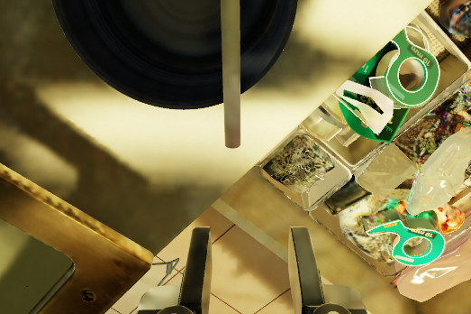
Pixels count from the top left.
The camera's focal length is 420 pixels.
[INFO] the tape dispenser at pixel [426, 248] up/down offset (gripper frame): 21.4 cm down.
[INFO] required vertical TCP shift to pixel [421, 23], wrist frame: 2.5 cm up.
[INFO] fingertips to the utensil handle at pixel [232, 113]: 0.8 cm left, then 3.3 cm up, then 5.3 cm forward.
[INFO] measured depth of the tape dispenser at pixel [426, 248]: 47.1 cm.
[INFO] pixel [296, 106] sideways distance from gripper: 2.9 cm right.
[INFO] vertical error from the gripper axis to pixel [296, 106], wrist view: 1.3 cm up.
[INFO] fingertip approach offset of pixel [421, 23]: 30.3 cm.
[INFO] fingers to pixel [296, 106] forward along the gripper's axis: 11.0 cm.
